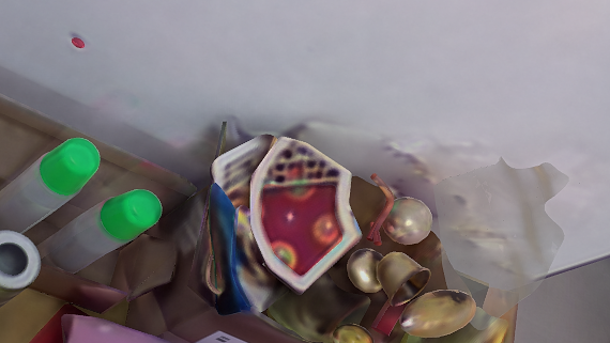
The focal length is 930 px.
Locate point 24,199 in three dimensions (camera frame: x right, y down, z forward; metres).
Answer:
(-0.157, 0.016, 0.523)

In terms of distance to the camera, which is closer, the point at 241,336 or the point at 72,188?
the point at 72,188

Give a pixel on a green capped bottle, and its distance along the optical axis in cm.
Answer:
(29,203), 52.3 cm

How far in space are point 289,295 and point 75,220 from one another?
132 mm

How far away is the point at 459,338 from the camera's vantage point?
58.0 centimetres

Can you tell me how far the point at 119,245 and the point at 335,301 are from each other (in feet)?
0.42

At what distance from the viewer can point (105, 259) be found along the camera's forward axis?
0.63 m

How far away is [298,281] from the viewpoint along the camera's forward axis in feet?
1.70

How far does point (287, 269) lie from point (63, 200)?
129 millimetres

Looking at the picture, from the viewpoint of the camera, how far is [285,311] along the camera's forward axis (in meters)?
0.53

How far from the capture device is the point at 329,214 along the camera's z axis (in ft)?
1.73

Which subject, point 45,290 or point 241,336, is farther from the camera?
point 45,290

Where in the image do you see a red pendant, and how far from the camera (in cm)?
(313, 195), 53.2 cm

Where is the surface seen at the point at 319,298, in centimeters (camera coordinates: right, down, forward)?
(0.8, 7.4, 54.1)

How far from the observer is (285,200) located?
531 millimetres

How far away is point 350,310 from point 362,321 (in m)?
0.02

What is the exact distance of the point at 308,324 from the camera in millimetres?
529

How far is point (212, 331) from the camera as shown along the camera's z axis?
554mm

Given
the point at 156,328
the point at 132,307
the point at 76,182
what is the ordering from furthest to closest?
the point at 132,307 > the point at 156,328 > the point at 76,182
